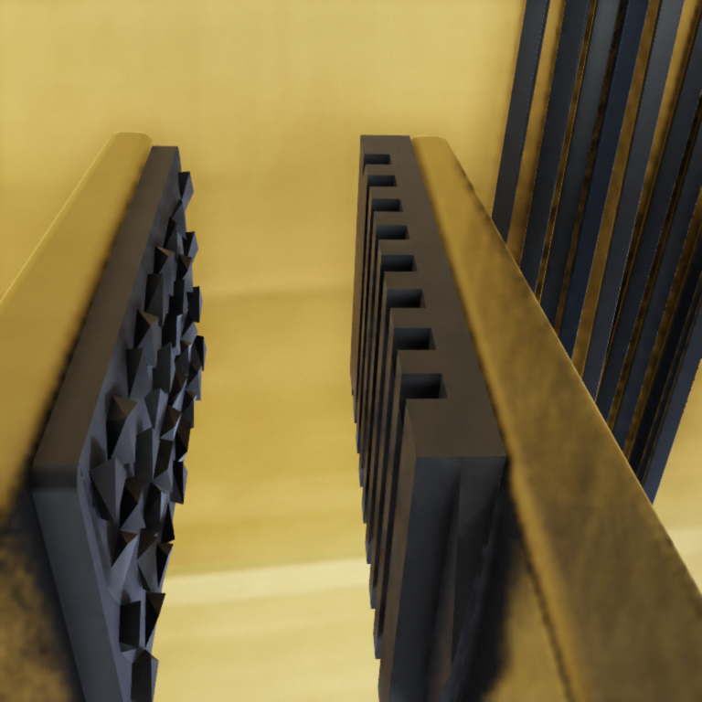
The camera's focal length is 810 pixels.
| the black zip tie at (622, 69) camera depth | 10.0 cm |
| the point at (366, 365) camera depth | 6.1 cm |
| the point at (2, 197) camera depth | 10.9 cm |
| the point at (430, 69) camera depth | 10.3 cm |
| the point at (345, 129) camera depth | 10.7 cm |
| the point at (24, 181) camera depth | 10.7 cm |
